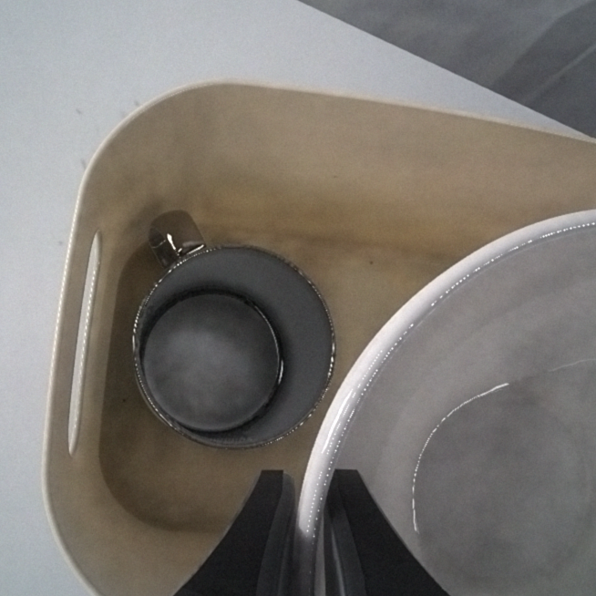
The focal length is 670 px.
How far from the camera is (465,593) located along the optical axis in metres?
0.153

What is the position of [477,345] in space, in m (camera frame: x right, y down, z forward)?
(0.039, 0.010, 0.148)

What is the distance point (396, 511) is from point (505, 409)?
0.113 feet

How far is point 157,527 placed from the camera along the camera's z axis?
0.317m

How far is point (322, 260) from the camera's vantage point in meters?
0.370

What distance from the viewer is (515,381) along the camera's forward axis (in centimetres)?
15.6

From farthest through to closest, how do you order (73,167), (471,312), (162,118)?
(73,167) > (162,118) > (471,312)

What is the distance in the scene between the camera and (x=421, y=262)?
38.3 cm

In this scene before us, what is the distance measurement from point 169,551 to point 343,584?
0.693 feet

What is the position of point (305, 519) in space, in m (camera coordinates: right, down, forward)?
(0.001, 0.032, 0.098)

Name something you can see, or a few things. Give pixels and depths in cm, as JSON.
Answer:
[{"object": "gray metal cup", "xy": [265, 375], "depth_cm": 34.9}]

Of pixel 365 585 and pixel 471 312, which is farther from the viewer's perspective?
pixel 471 312

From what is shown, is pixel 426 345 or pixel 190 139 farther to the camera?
pixel 190 139

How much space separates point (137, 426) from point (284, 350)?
0.083 metres

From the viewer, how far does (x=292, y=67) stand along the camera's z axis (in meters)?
0.391

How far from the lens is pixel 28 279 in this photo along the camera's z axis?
333 mm

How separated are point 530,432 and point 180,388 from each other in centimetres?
21.2

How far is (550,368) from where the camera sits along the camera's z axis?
15.5 centimetres
